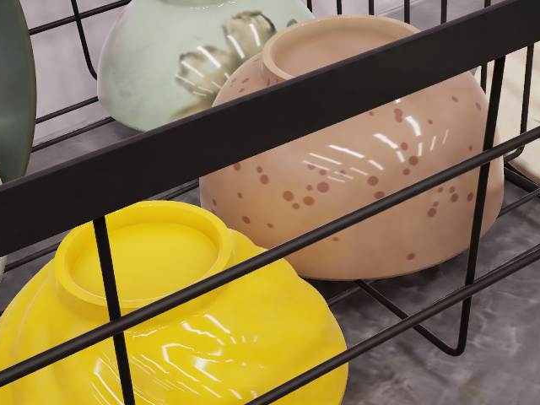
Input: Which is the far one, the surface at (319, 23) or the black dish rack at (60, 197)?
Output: the surface at (319, 23)
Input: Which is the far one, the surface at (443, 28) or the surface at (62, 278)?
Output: the surface at (62, 278)
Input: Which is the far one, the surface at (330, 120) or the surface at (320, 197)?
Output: the surface at (320, 197)
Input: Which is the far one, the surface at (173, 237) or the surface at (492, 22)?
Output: the surface at (173, 237)
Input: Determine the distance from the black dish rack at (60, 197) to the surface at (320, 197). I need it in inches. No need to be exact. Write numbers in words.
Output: seven inches
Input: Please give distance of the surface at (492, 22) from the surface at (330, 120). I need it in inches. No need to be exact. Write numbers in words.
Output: two inches
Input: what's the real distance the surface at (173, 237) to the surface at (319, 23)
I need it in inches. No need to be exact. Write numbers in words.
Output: five inches
